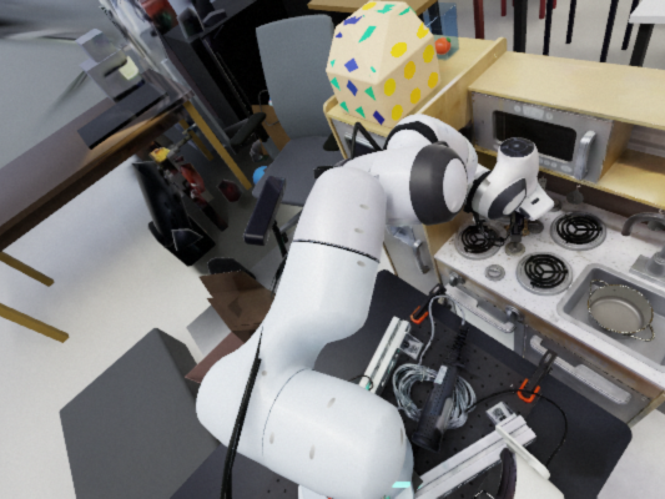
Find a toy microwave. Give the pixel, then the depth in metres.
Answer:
[562, 151], 0.779 metres

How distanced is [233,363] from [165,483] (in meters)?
1.259

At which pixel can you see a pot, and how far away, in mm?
(608, 310), 890 mm

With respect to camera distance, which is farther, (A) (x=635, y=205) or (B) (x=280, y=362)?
(A) (x=635, y=205)

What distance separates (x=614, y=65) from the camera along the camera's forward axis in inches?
27.90

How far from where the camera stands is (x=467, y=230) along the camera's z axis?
109.3 centimetres

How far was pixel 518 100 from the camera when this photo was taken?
30.03 inches

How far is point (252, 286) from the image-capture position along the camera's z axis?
4.356 ft

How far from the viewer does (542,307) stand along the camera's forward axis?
892mm

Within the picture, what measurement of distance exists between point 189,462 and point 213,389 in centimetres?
118.6

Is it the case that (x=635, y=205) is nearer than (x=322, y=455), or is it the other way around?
(x=322, y=455)

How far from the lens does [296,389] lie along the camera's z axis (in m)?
0.386

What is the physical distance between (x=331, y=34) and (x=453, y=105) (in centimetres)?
92.5

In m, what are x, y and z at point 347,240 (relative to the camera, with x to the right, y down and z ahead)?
(0.017, -0.010, 0.400)

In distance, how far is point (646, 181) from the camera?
0.724m

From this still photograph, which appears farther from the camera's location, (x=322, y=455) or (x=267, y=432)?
(x=267, y=432)

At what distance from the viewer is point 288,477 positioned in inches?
14.57

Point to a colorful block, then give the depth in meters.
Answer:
(379, 86), 0.736 meters

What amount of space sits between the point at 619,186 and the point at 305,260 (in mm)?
737

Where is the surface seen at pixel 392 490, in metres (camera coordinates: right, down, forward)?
(0.097, 0.389, 0.585)
